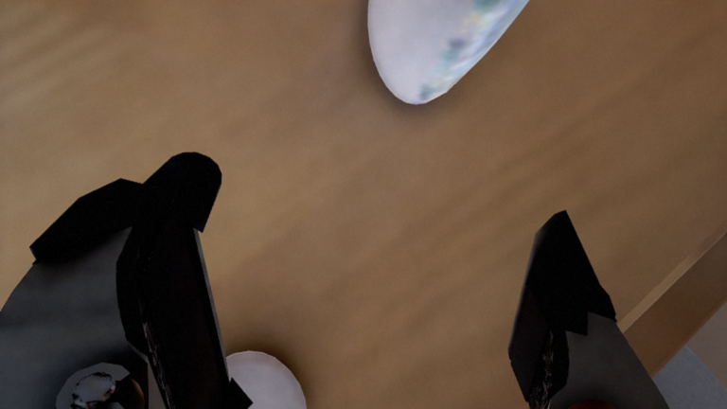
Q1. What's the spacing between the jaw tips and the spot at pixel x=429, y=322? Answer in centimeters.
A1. roughly 10.0cm

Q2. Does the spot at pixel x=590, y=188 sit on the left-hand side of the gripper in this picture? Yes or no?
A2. no

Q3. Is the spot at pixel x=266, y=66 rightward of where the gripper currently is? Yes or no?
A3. no

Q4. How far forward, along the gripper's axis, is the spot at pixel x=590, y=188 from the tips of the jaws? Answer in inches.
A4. roughly 3.8in

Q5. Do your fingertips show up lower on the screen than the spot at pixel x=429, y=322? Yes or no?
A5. no

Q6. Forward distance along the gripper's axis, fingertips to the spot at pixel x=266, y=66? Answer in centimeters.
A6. roughly 10.9cm

